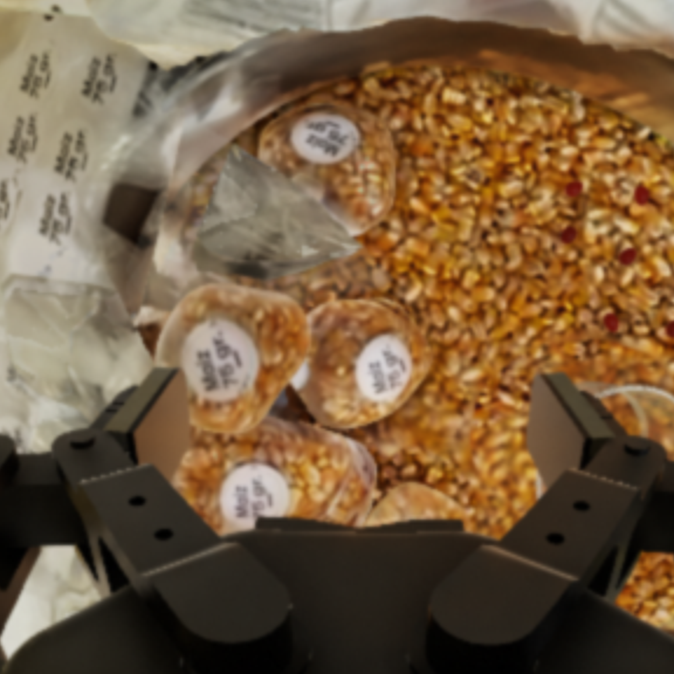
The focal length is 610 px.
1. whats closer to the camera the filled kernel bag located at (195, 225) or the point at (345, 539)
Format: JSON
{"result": "point at (345, 539)"}
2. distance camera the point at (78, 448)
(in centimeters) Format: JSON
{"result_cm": 10.3}
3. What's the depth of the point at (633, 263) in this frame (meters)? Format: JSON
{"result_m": 0.274}
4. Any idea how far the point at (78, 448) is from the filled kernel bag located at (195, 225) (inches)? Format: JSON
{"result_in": 6.1}
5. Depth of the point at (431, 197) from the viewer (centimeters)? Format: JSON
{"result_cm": 30.0}
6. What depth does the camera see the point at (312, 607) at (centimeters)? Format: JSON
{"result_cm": 7.1}
